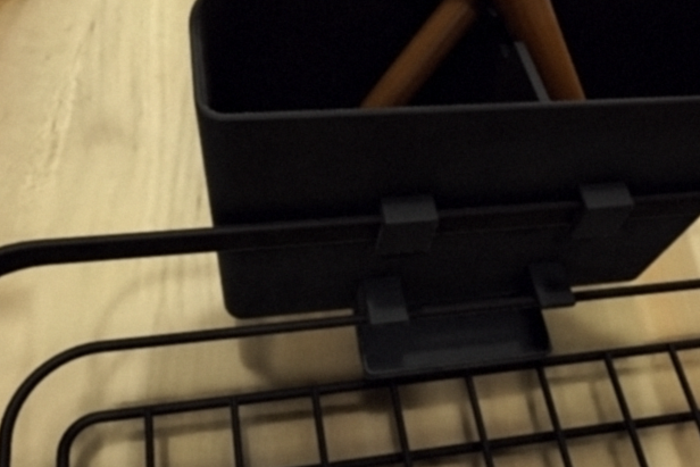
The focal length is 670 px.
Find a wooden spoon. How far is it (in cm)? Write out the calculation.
Location: (401, 78)
Edges: (413, 37), (443, 61)
Size in pixels = √((443 − 413)² + (61 − 37)²) = 38 px
Actual size ≈ 1.0 cm
Depth = focal length × actual size ÷ size in pixels = 670 × 1.0 ÷ 38 = 17.6 cm
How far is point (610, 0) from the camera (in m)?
0.187
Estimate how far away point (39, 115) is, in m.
0.281
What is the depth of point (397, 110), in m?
0.140
